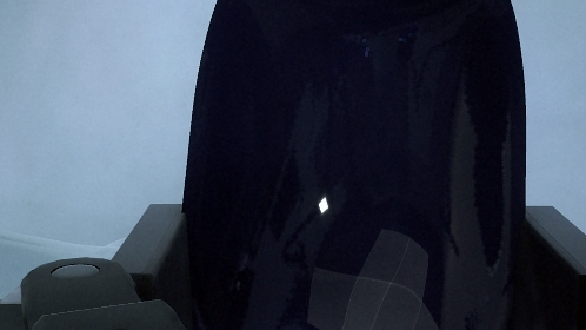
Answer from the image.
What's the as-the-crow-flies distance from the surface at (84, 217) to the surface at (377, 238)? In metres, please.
0.203 m.
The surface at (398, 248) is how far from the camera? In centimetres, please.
14.7 cm.
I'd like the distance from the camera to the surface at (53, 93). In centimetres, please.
33.9 cm.
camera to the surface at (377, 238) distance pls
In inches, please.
5.8 in.
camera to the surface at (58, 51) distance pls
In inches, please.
13.4 in.
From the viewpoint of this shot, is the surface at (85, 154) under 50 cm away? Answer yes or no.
Yes.
